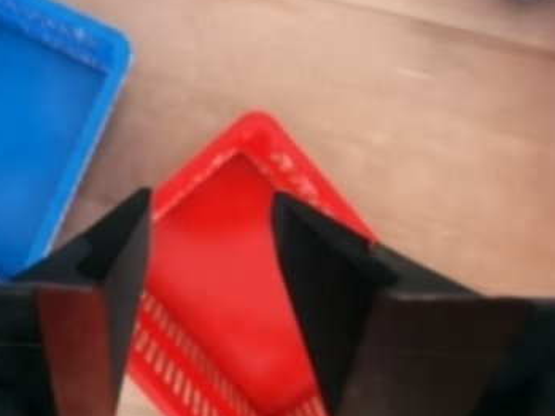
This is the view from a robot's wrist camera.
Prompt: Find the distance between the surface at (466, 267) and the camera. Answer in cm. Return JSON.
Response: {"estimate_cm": 25.3}

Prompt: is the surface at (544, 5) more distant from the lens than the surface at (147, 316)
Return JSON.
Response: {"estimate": true}

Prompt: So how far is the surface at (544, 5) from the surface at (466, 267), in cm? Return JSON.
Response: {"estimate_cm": 13.9}

